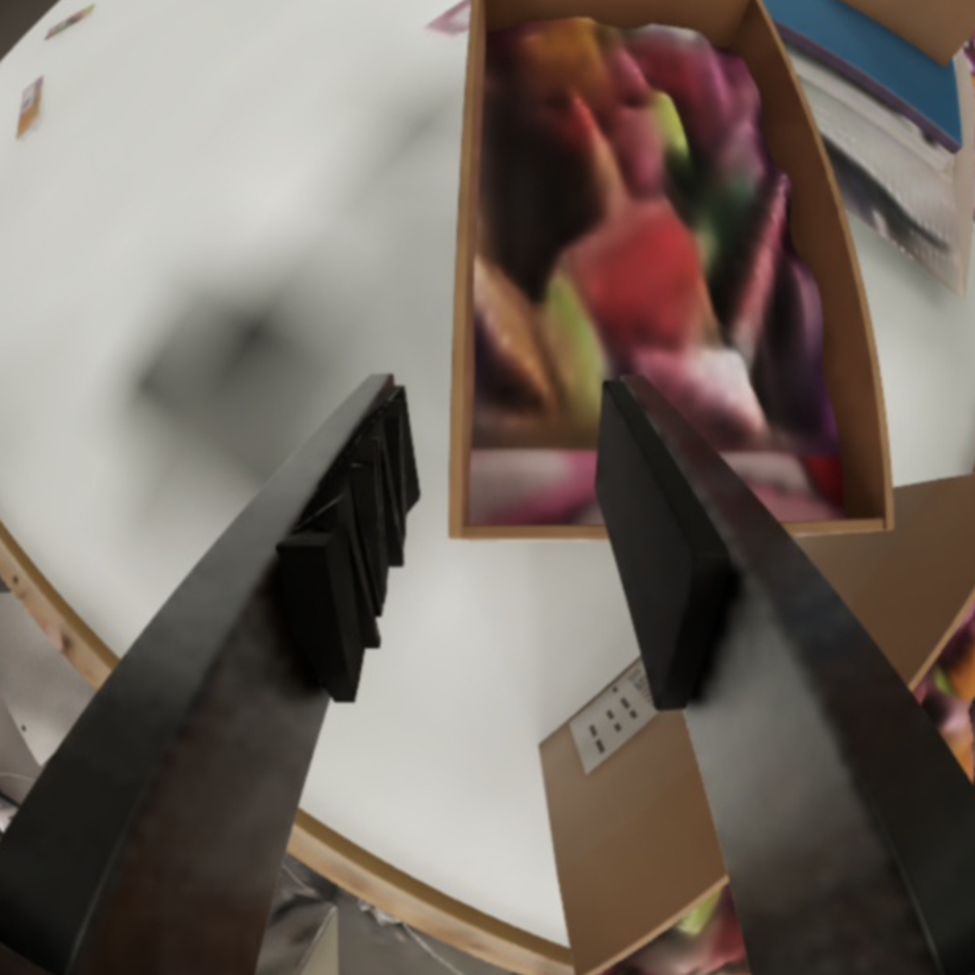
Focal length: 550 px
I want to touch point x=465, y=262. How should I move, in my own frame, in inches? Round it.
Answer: 0 inches to the left, 1 inch up, 2 inches forward.
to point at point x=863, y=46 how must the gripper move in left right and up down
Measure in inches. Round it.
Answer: 9 inches to the right, 7 inches up.
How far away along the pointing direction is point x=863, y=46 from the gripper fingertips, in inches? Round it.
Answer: 9 inches.
